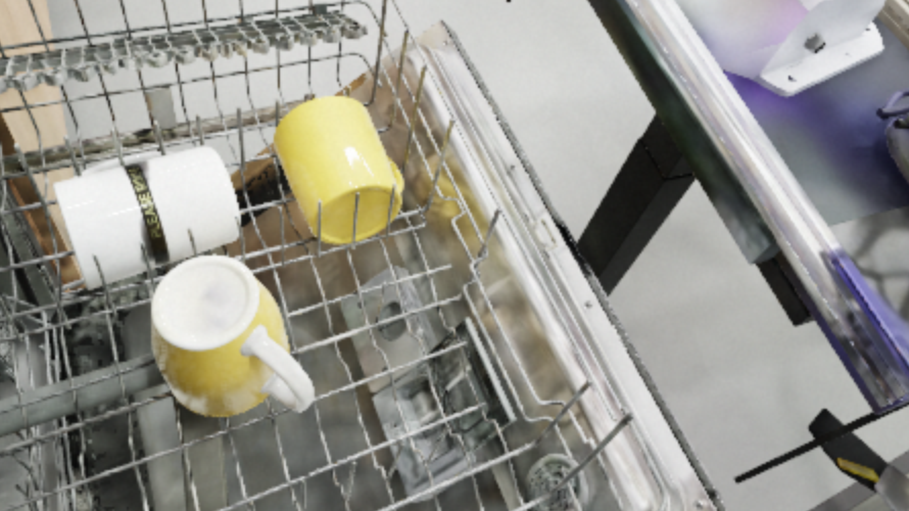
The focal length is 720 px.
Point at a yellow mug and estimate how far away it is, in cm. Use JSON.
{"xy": [340, 150], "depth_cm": 58.4}
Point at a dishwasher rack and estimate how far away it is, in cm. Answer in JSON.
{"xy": [125, 379], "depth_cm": 54.9}
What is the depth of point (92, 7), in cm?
152.7
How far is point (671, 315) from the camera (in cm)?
137.8
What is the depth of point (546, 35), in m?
1.791
